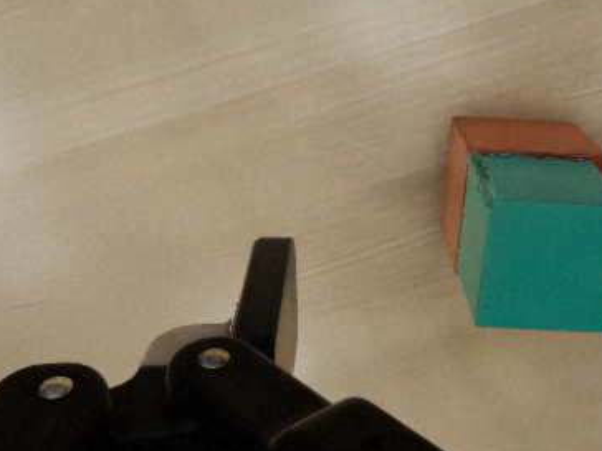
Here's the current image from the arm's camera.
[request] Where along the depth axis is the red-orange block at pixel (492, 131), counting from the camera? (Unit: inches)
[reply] approx. 12.8 in
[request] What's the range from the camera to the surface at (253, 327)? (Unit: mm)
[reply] approx. 120 mm
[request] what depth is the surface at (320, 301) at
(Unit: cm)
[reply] approx. 38.0 cm
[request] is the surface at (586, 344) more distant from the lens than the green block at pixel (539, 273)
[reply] yes
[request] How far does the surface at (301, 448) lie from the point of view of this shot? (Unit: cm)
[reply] approx. 8.7 cm
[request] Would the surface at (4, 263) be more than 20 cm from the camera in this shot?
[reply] yes
